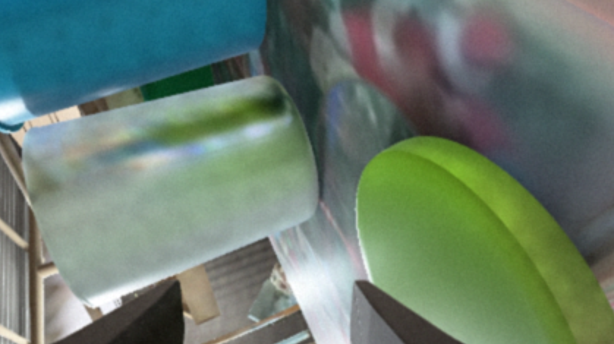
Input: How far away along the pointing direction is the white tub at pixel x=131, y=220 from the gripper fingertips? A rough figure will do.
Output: 0.16 m.
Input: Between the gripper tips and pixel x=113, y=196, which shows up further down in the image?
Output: The gripper tips.
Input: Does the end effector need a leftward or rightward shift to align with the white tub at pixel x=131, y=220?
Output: Left.
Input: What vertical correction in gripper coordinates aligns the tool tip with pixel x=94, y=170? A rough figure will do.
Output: Down by 0.03 m.
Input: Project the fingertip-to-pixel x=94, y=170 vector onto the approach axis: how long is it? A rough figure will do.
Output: 0.17 m.
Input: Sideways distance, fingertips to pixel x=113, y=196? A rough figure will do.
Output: Left by 0.10 m.
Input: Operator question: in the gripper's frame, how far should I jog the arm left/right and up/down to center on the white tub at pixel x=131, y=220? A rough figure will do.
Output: Left by 0.09 m and down by 0.06 m.
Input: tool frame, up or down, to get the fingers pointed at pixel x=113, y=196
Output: Down.
